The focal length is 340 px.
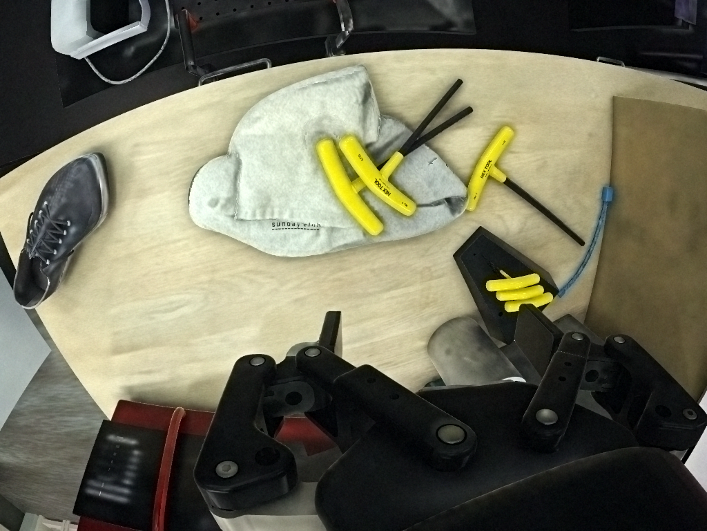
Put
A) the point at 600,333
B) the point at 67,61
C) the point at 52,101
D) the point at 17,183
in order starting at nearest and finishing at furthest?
1. the point at 17,183
2. the point at 67,61
3. the point at 600,333
4. the point at 52,101

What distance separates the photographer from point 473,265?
18.41 inches

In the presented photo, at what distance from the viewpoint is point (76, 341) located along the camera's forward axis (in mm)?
407

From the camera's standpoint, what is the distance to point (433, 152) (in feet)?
1.266

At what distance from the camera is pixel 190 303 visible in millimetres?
423

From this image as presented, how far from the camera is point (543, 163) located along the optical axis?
1.443 feet

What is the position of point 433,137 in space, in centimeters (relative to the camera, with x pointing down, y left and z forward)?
(-16.1, -10.1, 39.5)

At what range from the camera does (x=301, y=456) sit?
0.448 m

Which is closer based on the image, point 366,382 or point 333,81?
point 366,382

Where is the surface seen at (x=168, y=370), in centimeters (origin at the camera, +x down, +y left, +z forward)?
(16.8, 29.5, 46.2)

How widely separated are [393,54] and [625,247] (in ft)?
1.695

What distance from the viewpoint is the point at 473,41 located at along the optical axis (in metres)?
1.098

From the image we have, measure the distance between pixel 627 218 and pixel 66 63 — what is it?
39.00 inches

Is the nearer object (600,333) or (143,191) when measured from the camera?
(143,191)

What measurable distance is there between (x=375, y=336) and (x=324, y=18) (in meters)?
0.493

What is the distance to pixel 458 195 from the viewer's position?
0.404 metres
